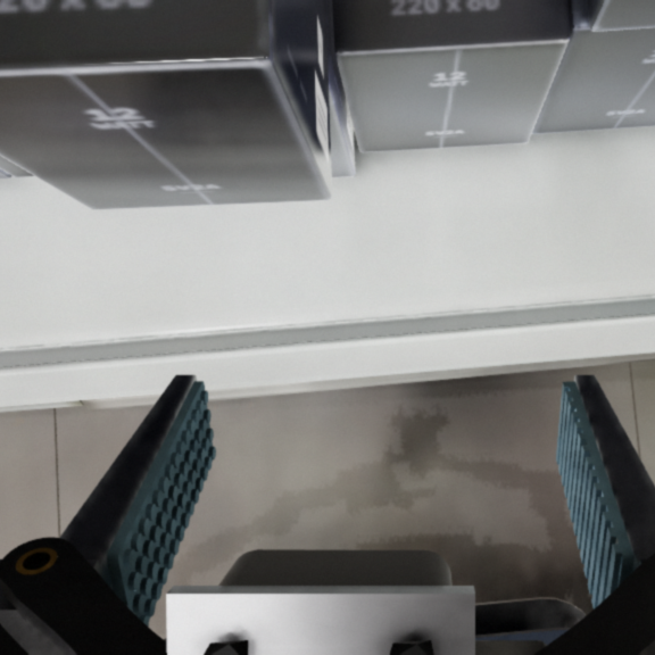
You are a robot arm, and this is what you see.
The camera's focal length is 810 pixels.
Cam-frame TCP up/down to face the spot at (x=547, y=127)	up
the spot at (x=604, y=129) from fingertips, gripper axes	8.7 centimetres to the right / 2.8 centimetres up / 17.5 centimetres forward
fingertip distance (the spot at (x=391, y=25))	11.9 centimetres
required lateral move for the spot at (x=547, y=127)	right
